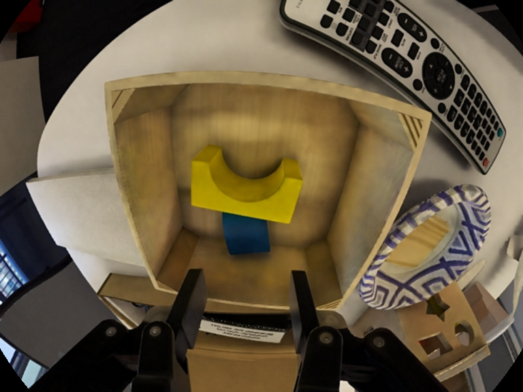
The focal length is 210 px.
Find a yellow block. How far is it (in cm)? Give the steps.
Location: (242, 201)
Edges: (191, 173), (298, 193)
Span in the image = sqrt((298 - 191)^2 + (193 - 173)^2) = 109 px
Actual span: about 5.9 cm
Distance = focal length * actual span / span in the image = 210 * 5.9 / 109 = 11.4 cm
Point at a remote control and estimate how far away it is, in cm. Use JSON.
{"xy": [437, 82], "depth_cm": 7.9}
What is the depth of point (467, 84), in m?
0.07
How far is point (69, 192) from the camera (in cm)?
14.8
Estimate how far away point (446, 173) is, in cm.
13.1
